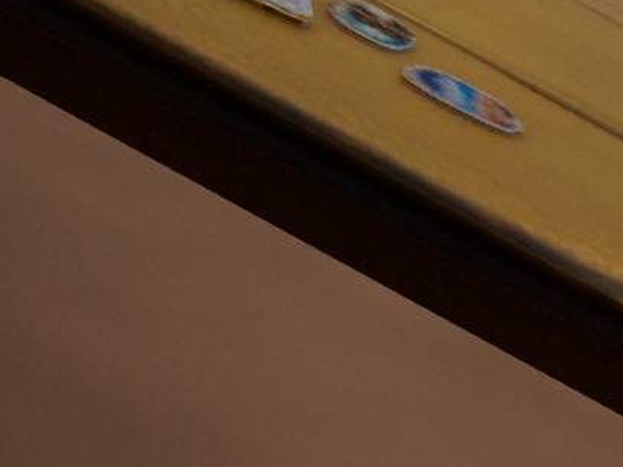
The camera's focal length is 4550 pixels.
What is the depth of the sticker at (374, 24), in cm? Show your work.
Actual span ≈ 4.8 cm
Opposite edges: (327, 1), (413, 44)
Span in the image = √((413 − 327)² + (44 − 1)²) = 96 px
Distance from the camera = focal length × actual span ÷ span in the image = 4550 × 4.8 ÷ 96 = 227.5 cm
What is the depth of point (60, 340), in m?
3.975
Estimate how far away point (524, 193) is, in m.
2.152
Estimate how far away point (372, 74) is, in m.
2.203
